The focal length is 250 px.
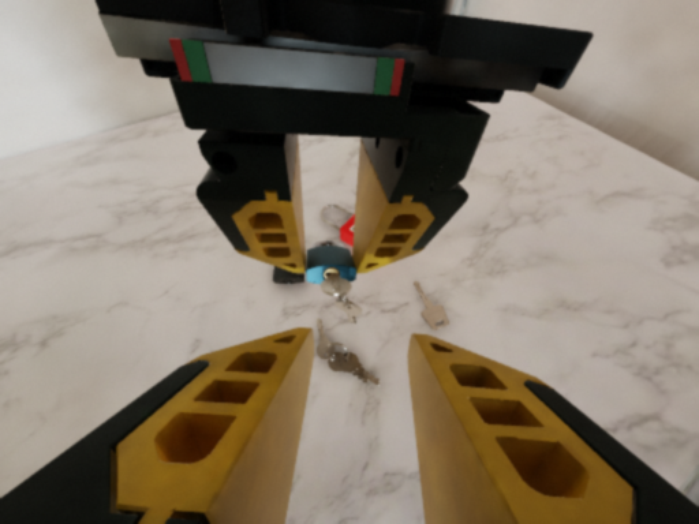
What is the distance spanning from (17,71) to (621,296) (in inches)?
30.03

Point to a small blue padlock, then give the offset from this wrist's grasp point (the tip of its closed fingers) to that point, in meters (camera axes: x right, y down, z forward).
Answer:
(331, 255), offset (-0.014, -0.031, 0.033)

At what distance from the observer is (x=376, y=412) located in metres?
0.203

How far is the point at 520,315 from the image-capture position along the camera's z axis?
0.245 metres

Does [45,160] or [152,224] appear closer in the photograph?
[152,224]

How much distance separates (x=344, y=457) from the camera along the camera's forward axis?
188 mm

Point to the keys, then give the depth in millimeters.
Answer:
(341,284), 114 millimeters

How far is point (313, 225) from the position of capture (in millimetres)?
306

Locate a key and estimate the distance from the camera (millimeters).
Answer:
(433, 314), 243 millimeters

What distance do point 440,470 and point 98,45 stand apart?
1.895 ft

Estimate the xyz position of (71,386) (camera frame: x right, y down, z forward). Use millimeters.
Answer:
(-236, 106, 214)

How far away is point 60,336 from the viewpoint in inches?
9.34

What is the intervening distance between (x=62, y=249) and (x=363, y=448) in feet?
1.271

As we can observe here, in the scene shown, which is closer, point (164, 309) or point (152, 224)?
point (164, 309)

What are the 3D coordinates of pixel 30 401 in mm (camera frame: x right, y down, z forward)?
(-263, 116, 209)

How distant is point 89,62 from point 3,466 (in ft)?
1.551

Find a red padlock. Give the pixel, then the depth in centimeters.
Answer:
(346, 228), 27.6 centimeters

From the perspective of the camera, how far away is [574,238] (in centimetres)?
29.3

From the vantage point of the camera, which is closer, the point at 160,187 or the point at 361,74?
the point at 361,74

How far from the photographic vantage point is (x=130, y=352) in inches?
9.01

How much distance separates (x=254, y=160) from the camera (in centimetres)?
6.4
